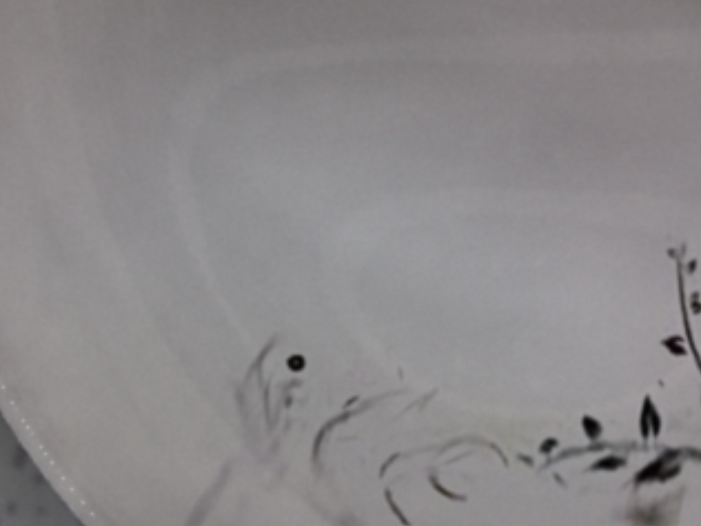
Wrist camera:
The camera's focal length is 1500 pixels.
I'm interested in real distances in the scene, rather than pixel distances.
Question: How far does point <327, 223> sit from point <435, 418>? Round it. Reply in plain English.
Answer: Somewhere around 3 centimeters.

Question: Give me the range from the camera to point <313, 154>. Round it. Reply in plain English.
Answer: 18 centimeters from the camera.

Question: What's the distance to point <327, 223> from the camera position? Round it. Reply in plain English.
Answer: It's about 18 centimeters away.

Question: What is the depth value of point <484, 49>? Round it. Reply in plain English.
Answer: It's 19 centimeters away.

